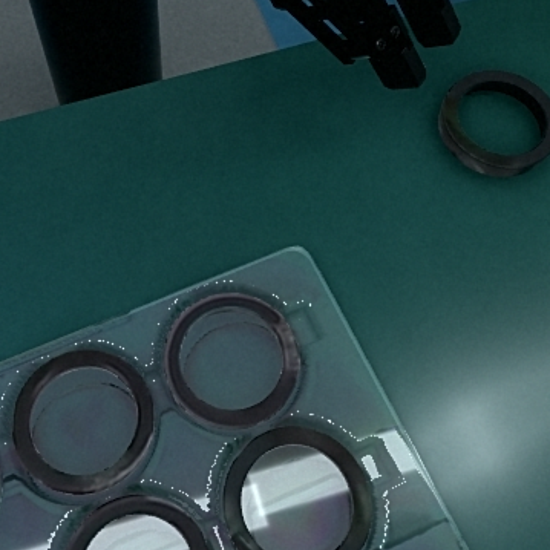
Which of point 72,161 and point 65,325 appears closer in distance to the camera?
point 65,325

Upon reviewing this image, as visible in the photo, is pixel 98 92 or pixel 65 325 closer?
pixel 65 325

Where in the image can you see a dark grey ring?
(455, 94)

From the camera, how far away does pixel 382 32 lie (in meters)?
0.284

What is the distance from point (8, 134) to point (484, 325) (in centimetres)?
24.1

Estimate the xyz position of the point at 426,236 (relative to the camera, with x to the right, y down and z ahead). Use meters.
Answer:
(0.070, -0.019, 0.348)

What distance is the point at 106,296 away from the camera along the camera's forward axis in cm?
32.1

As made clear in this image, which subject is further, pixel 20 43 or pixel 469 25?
pixel 20 43

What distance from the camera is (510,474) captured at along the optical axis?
31.3cm

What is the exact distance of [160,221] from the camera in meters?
0.337

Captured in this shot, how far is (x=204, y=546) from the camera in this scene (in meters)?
0.276

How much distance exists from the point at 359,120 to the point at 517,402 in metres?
0.150

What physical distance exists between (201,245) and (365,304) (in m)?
0.078

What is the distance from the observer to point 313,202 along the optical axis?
1.143ft

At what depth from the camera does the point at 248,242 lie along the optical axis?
338mm

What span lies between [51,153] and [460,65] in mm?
216

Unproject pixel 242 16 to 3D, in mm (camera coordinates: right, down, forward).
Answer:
(-44, -354, 970)

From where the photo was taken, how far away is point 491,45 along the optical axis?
15.48 inches
